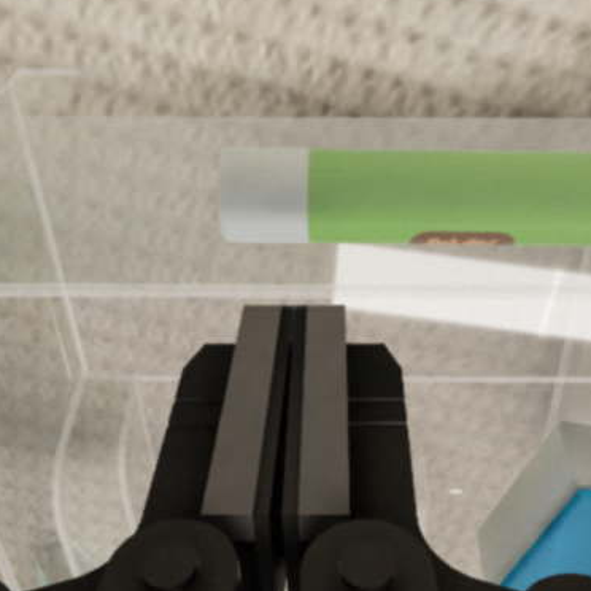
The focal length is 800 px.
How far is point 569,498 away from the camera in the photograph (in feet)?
0.518

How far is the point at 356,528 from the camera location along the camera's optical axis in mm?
74

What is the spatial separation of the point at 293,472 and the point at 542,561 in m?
0.107

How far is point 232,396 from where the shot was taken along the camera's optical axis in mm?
91

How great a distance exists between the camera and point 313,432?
85mm

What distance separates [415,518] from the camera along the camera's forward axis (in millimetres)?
80

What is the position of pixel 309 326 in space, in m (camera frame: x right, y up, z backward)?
(0.002, -0.004, -0.101)

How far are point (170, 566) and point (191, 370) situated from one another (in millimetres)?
34

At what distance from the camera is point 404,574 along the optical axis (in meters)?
0.069

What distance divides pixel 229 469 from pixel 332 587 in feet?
0.059

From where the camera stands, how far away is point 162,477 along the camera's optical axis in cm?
8.7

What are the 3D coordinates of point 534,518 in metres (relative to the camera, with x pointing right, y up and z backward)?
(0.052, -0.048, -0.168)

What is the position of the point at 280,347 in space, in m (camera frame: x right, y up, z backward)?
(-0.002, -0.006, -0.097)

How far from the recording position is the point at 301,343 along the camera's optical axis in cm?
9.8

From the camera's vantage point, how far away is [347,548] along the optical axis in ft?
0.230
